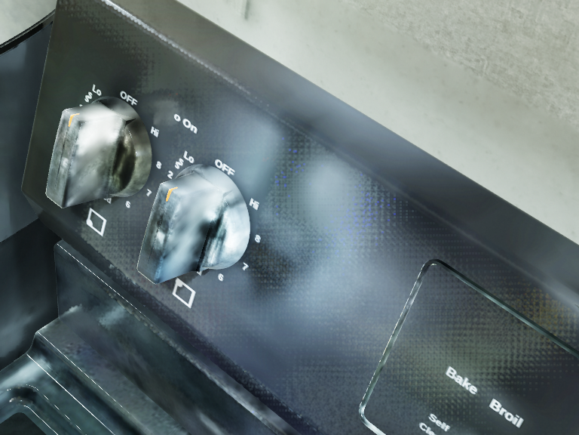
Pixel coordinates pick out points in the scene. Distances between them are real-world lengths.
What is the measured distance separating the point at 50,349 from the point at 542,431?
0.381 m

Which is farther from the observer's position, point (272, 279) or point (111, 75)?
point (111, 75)

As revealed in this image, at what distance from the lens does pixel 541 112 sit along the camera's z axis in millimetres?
489

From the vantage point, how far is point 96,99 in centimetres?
53.2

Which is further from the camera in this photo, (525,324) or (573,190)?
(573,190)

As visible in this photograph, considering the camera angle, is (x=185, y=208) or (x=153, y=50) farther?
(x=153, y=50)

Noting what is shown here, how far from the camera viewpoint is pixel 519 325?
410 mm

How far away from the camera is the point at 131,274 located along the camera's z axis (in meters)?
0.552

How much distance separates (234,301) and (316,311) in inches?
2.07

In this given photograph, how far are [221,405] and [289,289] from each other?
5.58 inches

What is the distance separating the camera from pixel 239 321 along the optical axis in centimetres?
50.9

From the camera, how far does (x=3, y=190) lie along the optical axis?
23.90 inches

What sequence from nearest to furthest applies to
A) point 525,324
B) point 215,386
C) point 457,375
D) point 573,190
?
point 525,324 < point 457,375 < point 573,190 < point 215,386

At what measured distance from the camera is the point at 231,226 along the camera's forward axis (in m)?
0.483

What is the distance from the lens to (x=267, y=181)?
475 mm

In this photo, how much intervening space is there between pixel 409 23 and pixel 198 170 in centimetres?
13.8

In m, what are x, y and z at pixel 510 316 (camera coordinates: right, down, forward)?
(0.094, 0.042, 0.412)

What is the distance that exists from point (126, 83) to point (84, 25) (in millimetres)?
42

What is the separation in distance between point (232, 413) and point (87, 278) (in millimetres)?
134

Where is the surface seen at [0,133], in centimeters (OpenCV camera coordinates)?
(-17.2, -5.0, 58.0)

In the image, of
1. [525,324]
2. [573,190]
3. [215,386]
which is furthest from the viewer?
[215,386]

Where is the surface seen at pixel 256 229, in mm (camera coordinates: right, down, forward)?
(-16, 6, 487)

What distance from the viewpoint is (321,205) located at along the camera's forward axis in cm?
45.8
